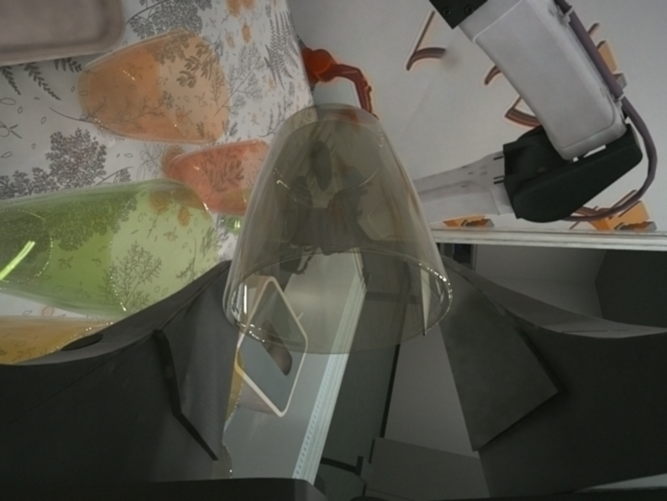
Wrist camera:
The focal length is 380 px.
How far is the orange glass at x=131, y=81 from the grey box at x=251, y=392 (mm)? 353 mm
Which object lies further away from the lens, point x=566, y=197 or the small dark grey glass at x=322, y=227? point x=566, y=197
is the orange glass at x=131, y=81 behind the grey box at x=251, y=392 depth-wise nope
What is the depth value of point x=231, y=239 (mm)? 508 mm
